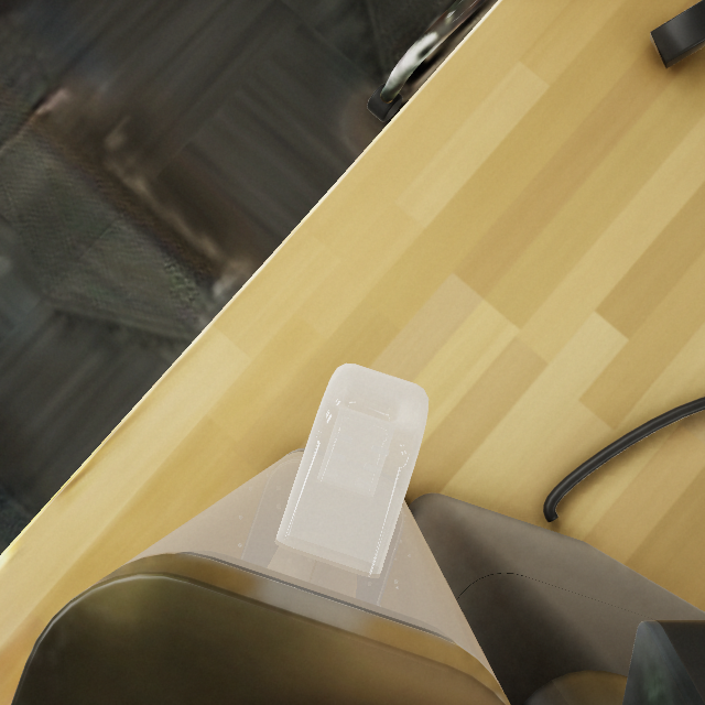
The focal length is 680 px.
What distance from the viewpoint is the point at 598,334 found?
1.350ft

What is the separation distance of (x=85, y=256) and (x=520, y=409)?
965mm

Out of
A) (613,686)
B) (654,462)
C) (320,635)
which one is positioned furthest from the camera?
(654,462)

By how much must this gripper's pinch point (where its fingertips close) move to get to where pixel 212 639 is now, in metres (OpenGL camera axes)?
(-0.007, -0.010, -0.013)

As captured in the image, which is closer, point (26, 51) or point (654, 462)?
point (654, 462)

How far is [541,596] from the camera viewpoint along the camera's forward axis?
0.183 metres

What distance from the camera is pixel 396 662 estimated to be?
0.097 meters

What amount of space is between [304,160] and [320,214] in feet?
2.634

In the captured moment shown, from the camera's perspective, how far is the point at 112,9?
1.204 meters

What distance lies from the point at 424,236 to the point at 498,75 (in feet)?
0.369

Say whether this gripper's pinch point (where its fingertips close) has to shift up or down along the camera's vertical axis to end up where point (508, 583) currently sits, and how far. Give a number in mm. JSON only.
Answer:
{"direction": "down", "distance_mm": 35}

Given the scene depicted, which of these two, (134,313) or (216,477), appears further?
(134,313)

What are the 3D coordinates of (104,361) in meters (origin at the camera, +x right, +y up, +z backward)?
(-0.421, -0.016, -1.153)

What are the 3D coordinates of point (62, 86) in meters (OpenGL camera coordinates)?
(-0.509, 0.467, -1.193)

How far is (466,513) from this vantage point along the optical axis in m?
0.334

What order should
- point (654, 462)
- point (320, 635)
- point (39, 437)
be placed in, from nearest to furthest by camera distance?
point (320, 635), point (654, 462), point (39, 437)

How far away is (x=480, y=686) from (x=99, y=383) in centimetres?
114.4

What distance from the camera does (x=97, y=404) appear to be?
1.147m

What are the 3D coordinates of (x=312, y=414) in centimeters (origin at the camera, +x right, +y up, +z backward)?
(-2.4, -3.7, -40.9)

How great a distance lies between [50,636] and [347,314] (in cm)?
32.5

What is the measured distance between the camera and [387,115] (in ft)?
3.768

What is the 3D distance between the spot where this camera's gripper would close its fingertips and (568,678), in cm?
7.6

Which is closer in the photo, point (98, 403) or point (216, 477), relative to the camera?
point (216, 477)

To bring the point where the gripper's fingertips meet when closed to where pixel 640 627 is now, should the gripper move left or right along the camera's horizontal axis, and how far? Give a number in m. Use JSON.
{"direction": "right", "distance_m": 0.042}

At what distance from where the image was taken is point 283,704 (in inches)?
3.81

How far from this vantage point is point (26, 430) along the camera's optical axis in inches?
45.07

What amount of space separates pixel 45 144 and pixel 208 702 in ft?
4.171
